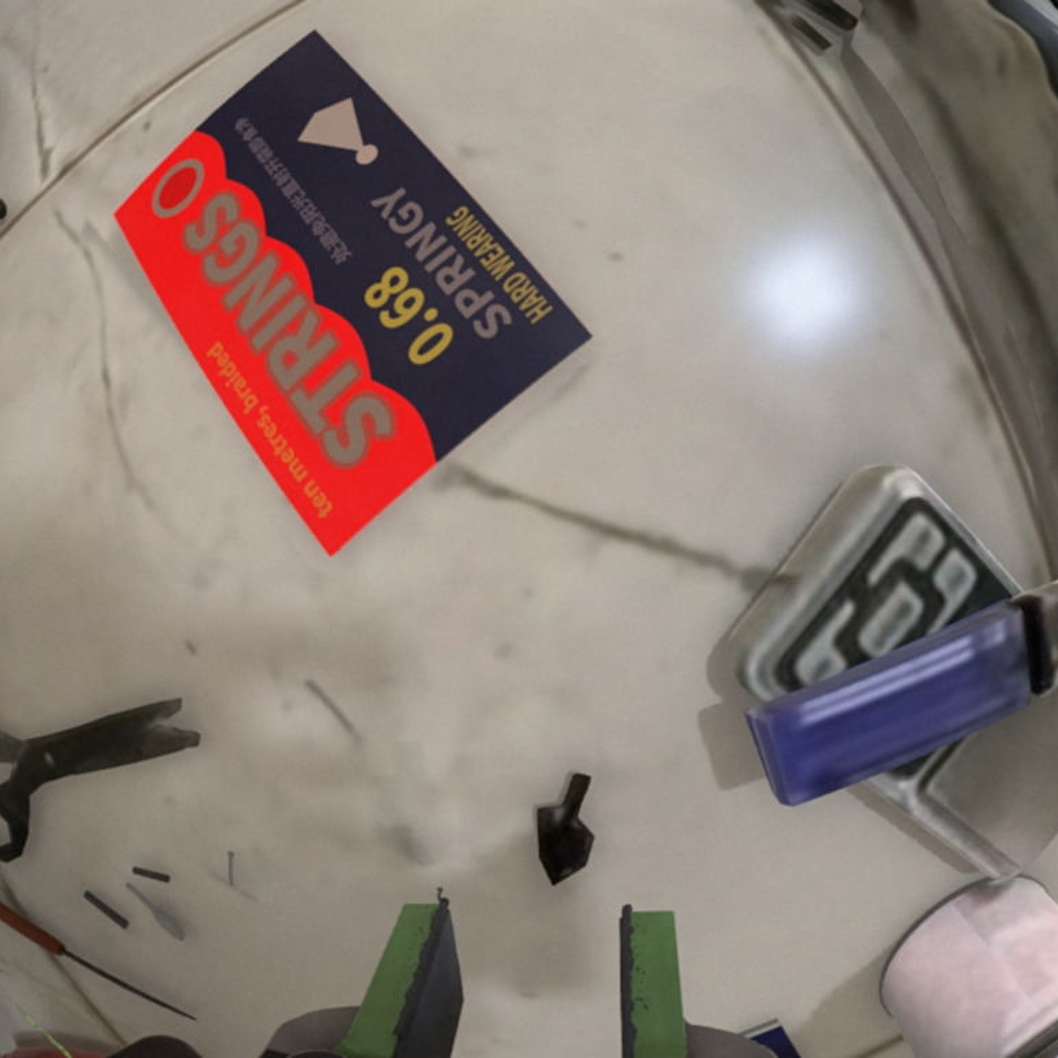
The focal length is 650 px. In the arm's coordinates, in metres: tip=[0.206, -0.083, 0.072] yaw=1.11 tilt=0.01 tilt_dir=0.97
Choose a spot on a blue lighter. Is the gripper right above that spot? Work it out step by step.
Blue lighter: at (942, 693)
Spot straight below the gripper: (557, 808)
Gap right in the image ≈ 0.084 m
Gap up in the image ≈ 0.035 m
Image right, in the arm's axes = (cos(yaw), sin(yaw)) = (cos(1.11), sin(1.11)) = (0.445, 0.896)
Image up, in the arm's axes = (-sin(yaw), cos(yaw)) = (-0.896, 0.445)
Move = gap right * image right + gap up * image up = 0.084 * (0.445, 0.896) + 0.035 * (-0.896, 0.445) = (0.006, 0.091) m
Goal = tip + move = (0.206, -0.083) + (0.006, 0.091) = (0.212, 0.008) m
Length of the move = sqrt(0.006^2 + 0.091^2) = 0.091 m
Lined up (within 0.02 m)? 0.091 >= 0.02, so no
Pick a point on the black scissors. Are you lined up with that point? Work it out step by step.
Black scissors: at (126, 732)
Spot straight below the gripper: (557, 808)
Gap right in the image ≈ -0.128 m
Gap up in the image ≈ 0.010 m
Image right, in the arm's axes = (cos(yaw), sin(yaw)) = (cos(1.11), sin(1.11)) = (0.445, 0.896)
Image up, in the arm's axes = (-sin(yaw), cos(yaw)) = (-0.896, 0.445)
Move = gap right * image right + gap up * image up = -0.128 * (0.445, 0.896) + 0.010 * (-0.896, 0.445) = (-0.066, -0.110) m
Goal = tip + move = (0.206, -0.083) + (-0.066, -0.110) = (0.140, -0.193) m
Length of the move = sqrt((-0.066)^2 + (-0.110)^2) = 0.128 m
Lined up (within 0.02 m)? 0.128 >= 0.02, so no
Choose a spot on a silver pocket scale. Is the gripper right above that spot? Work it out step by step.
Silver pocket scale: at (820, 615)
Spot straight below the gripper: (557, 808)
Gap right in the image ≈ 0.058 m
Gap up in the image ≈ 0.052 m
Image right, in the arm's axes = (cos(yaw), sin(yaw)) = (cos(1.11), sin(1.11)) = (0.445, 0.896)
Image up, in the arm's axes = (-sin(yaw), cos(yaw)) = (-0.896, 0.445)
Move = gap right * image right + gap up * image up = 0.058 * (0.445, 0.896) + 0.052 * (-0.896, 0.445) = (-0.021, 0.075) m
Goal = tip + move = (0.206, -0.083) + (-0.021, 0.075) = (0.185, -0.008) m
Length of the move = sqrt((-0.021)^2 + 0.075^2) = 0.078 m
Lined up (within 0.02 m)? 0.078 >= 0.02, so no
